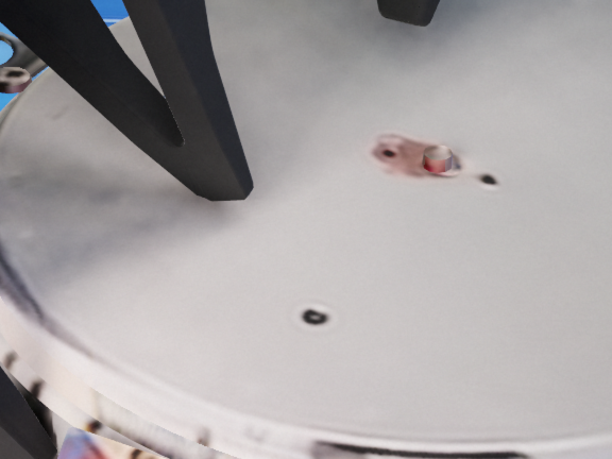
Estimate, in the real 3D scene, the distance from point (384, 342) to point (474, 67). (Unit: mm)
99 millimetres
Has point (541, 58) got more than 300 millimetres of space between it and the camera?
yes
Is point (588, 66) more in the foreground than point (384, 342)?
no
